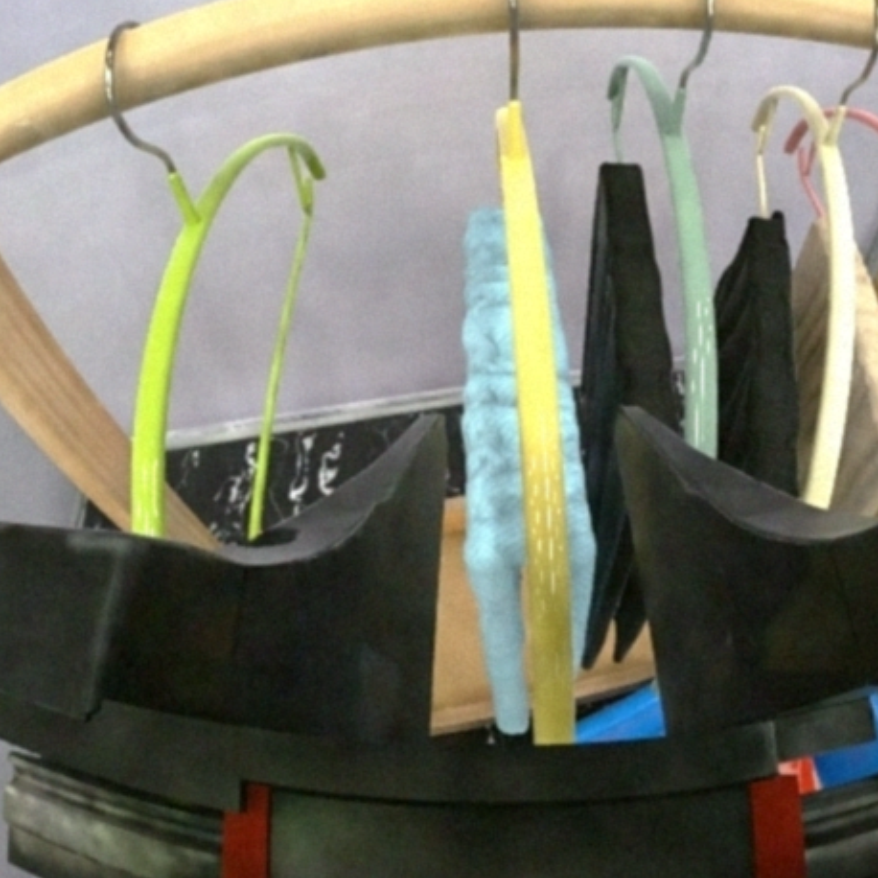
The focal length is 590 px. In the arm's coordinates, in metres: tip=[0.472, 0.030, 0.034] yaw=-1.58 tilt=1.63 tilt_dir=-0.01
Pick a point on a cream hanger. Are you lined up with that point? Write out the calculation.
Cream hanger: at (829, 422)
Going straight down, the gripper lands at: (530, 447)
Error right in the image ~ 0.118 m
Error up in the image ~ 0.031 m
Image right, in the arm's axes = (cos(yaw), sin(yaw)) = (cos(-1.58), sin(-1.58)) = (-0.009, -1.000)
Image up, in the arm's axes = (-sin(yaw), cos(yaw)) = (1.000, -0.009)
Move = error right * image right + error up * image up = 0.118 * (-0.009, -1.000) + 0.031 * (1.000, -0.009) = (0.030, -0.118) m
Target = tip + move = (0.472, 0.030) + (0.030, -0.118) = (0.502, -0.088) m
Distance to move = sqrt(0.030**2 + (-0.118)**2) = 0.122 m
Lined up (within 0.02 m)? 0.122 >= 0.02, so no
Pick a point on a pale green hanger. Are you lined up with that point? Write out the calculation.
Pale green hanger: at (706, 439)
Going straight down, the gripper lands at: (530, 447)
Error right in the image ~ 0.063 m
Error up in the image ~ 0.023 m
Image right, in the arm's axes = (cos(yaw), sin(yaw)) = (cos(-1.58), sin(-1.58)) = (-0.009, -1.000)
Image up, in the arm's axes = (-sin(yaw), cos(yaw)) = (1.000, -0.009)
Move = error right * image right + error up * image up = 0.063 * (-0.009, -1.000) + 0.023 * (1.000, -0.009) = (0.022, -0.063) m
Target = tip + move = (0.472, 0.030) + (0.022, -0.063) = (0.494, -0.033) m
Distance to move = sqrt(0.022**2 + (-0.063)**2) = 0.067 m
Lined up (within 0.02 m)? 0.067 >= 0.02, so no
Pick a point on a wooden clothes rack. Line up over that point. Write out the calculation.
Wooden clothes rack: at (73, 420)
Going straight down, the gripper lands at: (530, 447)
Error right in the image ~ -0.237 m
Error up in the image ~ 0.067 m
Image right, in the arm's axes = (cos(yaw), sin(yaw)) = (cos(-1.58), sin(-1.58)) = (-0.009, -1.000)
Image up, in the arm's axes = (-sin(yaw), cos(yaw)) = (1.000, -0.009)
Move = error right * image right + error up * image up = -0.237 * (-0.009, -1.000) + 0.067 * (1.000, -0.009) = (0.069, 0.236) m
Target = tip + move = (0.472, 0.030) + (0.069, 0.236) = (0.541, 0.266) m
Distance to move = sqrt(0.069**2 + 0.236**2) = 0.246 m
Lined up before moving (within 0.02 m)? 0.246 >= 0.02, so no
